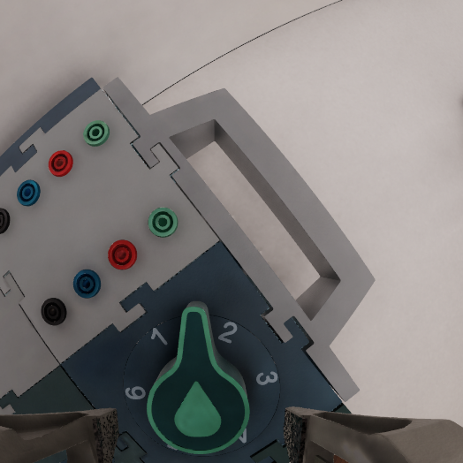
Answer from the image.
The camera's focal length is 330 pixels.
The control box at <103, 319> right of the gripper? Return a boolean.
=> false
distance left right from fingers to the point at <323, 187>?
=> right 86 millimeters
In the direction the gripper is pointing, how far off is the control box?
=> 36 millimeters
